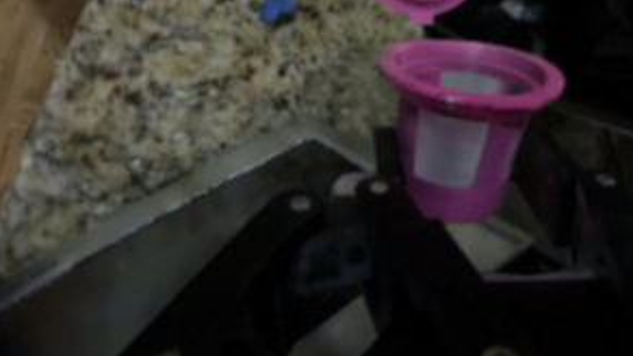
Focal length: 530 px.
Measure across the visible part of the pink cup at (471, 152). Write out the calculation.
Actual size ≈ 5.8 cm
Endpoints: (471, 41), (471, 223)
Apparent size = 223 - 41 = 182 px
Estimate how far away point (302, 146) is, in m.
0.382
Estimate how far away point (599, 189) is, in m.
0.118
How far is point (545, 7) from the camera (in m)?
0.496
